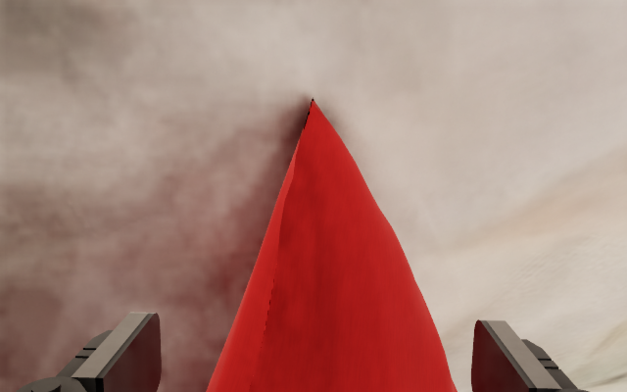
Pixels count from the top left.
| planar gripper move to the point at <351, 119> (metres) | 0.01 right and 0.06 up |
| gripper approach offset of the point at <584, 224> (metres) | 0.15 |
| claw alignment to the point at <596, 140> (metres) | 0.13 right and 0.05 up |
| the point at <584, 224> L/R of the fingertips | right |
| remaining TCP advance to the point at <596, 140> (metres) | 0.11 |
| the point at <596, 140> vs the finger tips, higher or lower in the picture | higher |
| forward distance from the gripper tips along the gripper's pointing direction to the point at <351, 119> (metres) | 0.07 |
